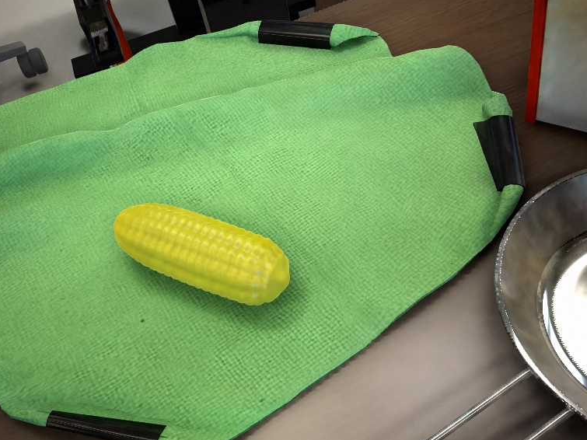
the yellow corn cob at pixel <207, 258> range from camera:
297 mm
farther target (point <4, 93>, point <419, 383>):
point <4, 93>
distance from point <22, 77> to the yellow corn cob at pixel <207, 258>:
1535 mm
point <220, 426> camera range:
276 mm
